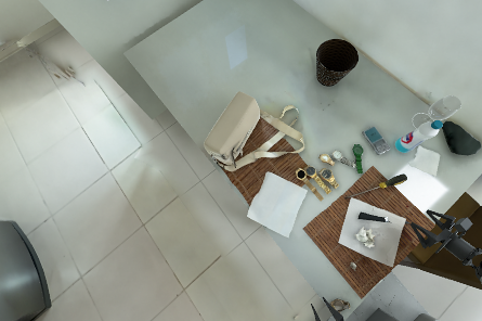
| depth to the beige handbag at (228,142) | 1067 mm. |
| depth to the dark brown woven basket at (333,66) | 1339 mm. |
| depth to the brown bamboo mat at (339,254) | 1046 mm. |
